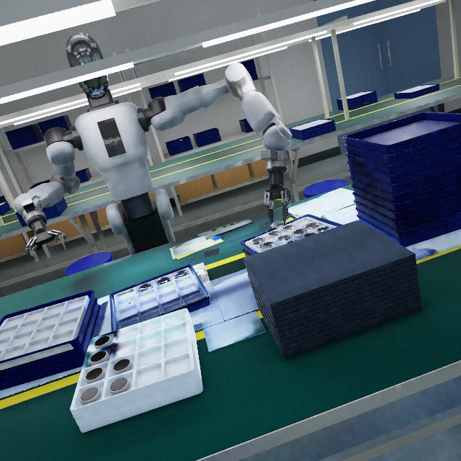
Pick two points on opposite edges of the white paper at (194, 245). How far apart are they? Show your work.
Physical size ~ 17.5 cm
Edges: (171, 254), (210, 239)
Size in the image = sqrt((210 - 171)**2 + (254 - 239)**2) = 42 px
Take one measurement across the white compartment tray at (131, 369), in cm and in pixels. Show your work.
Physical size ~ 27.4 cm
Edges: (75, 389), (197, 348)
Size in the image = sqrt((197 - 75)**2 + (389 - 348)**2) = 129 px
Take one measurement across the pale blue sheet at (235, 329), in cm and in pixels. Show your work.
Physical size ~ 14.6 cm
Edges: (206, 340), (260, 321)
Size in the image = sqrt((260 - 206)**2 + (340 - 321)**2) = 57 px
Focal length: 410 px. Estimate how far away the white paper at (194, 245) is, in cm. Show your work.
Depth = focal length * physical size / size in the image = 410 * 17.5 / 42 = 170.8 cm
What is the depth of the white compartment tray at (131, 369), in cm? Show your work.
Depth = focal length * physical size / size in the image = 410 * 27.4 / 129 = 87.1 cm
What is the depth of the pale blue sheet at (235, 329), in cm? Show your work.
Depth = focal length * physical size / size in the image = 410 * 14.6 / 57 = 105.0 cm
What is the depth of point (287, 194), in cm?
141.7
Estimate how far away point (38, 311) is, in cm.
129.6
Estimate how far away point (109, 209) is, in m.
1.766
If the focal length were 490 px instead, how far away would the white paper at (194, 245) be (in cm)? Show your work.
Depth = focal length * physical size / size in the image = 490 * 17.5 / 42 = 204.2 cm
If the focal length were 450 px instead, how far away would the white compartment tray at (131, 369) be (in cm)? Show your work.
Depth = focal length * physical size / size in the image = 450 * 27.4 / 129 = 95.6 cm
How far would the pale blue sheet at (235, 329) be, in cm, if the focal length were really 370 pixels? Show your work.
Depth = focal length * physical size / size in the image = 370 * 14.6 / 57 = 94.8 cm
